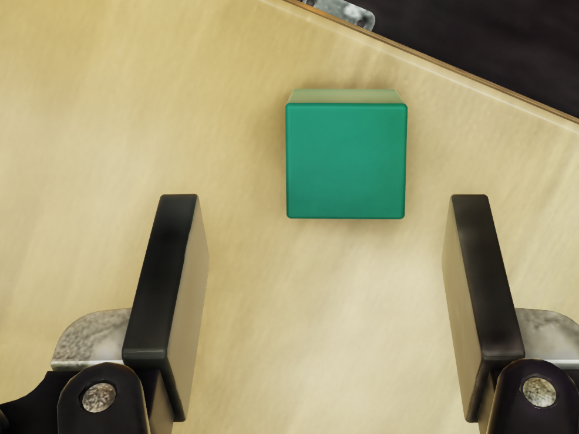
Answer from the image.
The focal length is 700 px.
- What does the small green cube at (325, 151) measure across?
- 25 millimetres.
